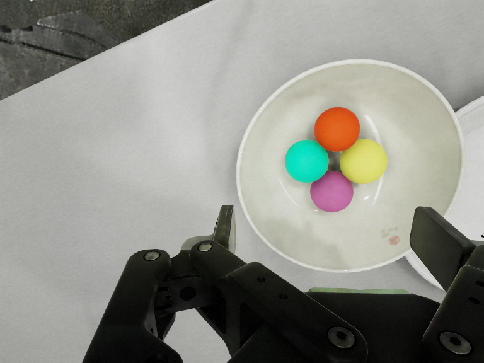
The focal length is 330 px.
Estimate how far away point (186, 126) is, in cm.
32.9
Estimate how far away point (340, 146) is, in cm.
27.8
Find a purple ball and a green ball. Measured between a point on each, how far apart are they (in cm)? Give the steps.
Purple ball: at (334, 195), depth ≈ 28.9 cm
Green ball: at (314, 157), depth ≈ 28.1 cm
Gap in the image plane ≈ 3.8 cm
Depth gap = 28.9 - 28.1 = 0.8 cm
Distance = √(gap in the image plane² + depth gap²) = √(3.8² + 0.8²) = 3.9 cm
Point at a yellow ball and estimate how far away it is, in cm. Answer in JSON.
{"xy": [352, 163], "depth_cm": 28.3}
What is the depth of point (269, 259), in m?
0.376
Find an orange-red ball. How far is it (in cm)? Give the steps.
Location: (336, 127)
Edge pixels: (320, 145), (353, 113)
Apparent size = √((353 - 320)² + (145 - 113)²) = 46 px
Physical size ≈ 3.8 cm
Distance = focal length · physical size / apparent size = 330 · 3.8 / 46 = 27.3 cm
